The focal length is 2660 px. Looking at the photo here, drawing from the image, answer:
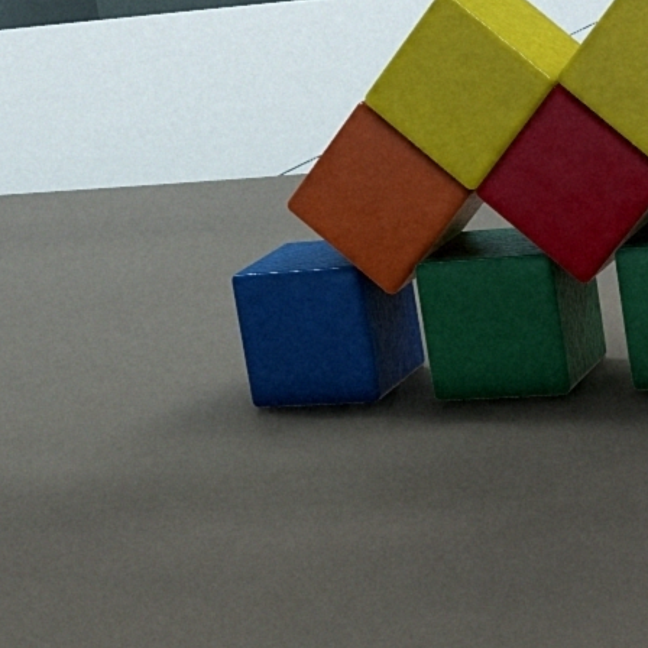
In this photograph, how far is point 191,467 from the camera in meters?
0.878

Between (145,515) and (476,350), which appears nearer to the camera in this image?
(145,515)

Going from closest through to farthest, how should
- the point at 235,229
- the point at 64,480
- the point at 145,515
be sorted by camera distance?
1. the point at 145,515
2. the point at 64,480
3. the point at 235,229

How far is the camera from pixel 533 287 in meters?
0.883

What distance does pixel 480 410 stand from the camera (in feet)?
2.920

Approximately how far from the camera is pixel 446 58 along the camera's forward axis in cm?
87.2

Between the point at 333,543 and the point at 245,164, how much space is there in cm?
70.8

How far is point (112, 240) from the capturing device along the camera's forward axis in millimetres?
1296

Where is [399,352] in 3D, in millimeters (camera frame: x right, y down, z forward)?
(27, 10, 938)

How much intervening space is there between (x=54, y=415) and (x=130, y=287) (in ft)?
0.691

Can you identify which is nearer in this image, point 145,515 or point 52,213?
point 145,515

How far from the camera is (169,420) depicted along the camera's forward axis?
3.095ft

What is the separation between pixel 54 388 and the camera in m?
1.018

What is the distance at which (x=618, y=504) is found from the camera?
0.768 m

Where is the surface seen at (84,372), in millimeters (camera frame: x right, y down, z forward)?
(-93, 19, 1035)

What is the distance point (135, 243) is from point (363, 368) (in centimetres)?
38.0

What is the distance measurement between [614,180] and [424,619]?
8.49 inches
